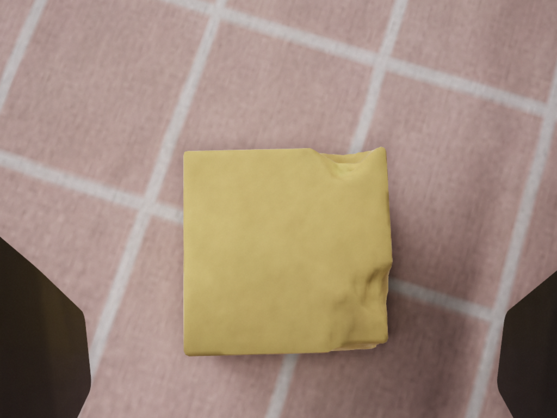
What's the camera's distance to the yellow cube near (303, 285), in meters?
Estimated at 0.105 m.

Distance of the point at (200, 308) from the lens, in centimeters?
10.5 cm.

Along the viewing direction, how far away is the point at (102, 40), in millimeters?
I'd say 150 mm.

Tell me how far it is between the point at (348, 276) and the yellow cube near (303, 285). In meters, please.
Estimated: 0.007 m.

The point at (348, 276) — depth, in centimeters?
Around 10.5 cm.

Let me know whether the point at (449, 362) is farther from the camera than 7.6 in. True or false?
False.

